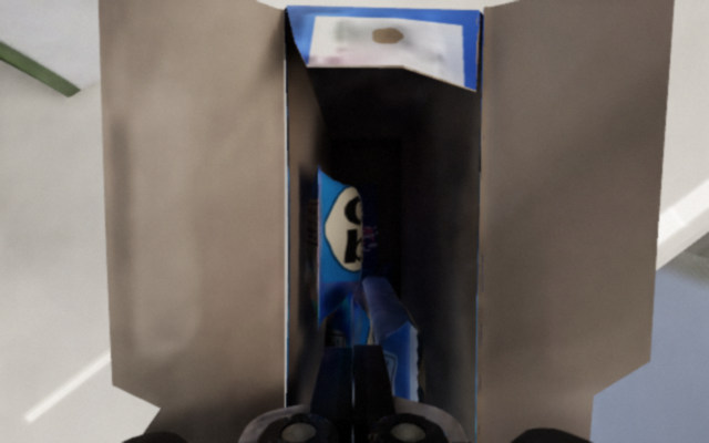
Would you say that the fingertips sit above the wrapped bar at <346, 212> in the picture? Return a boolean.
False
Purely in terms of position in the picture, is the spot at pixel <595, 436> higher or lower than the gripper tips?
Lower
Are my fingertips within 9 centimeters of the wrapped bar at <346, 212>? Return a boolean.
True
